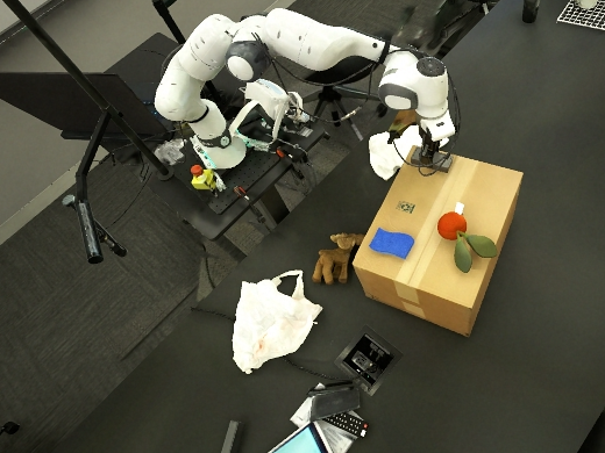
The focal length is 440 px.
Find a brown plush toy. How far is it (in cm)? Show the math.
Pixel: (324, 261)
Edges: (326, 283), (345, 233)
Apparent size = √((345 - 326)² + (283 - 233)²) = 53 px
True size ≈ 18.9 cm
Distance from the camera = focal length · true size / apparent size = 440 · 18.9 / 53 = 156.9 cm
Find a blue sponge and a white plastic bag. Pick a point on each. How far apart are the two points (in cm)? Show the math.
Blue sponge: pixel (382, 241), depth ≈ 126.5 cm
White plastic bag: pixel (280, 335), depth ≈ 134.5 cm
Offset in the image plane ≈ 42.0 cm
Depth offset = 134.5 - 126.5 = 8.0 cm
Distance = √(offset in the image plane² + depth offset²) = √(42.0² + 8.0²) = 42.8 cm
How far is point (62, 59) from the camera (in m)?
1.21
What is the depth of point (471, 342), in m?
1.36
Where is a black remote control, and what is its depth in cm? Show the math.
Pixel: (358, 424)
Edges: (333, 415), (366, 431)
Apparent size = √((366 - 333)² + (431 - 415)²) = 37 px
True size ≈ 10.7 cm
Distance from the camera = focal length · true size / apparent size = 440 · 10.7 / 37 = 127.2 cm
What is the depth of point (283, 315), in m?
1.45
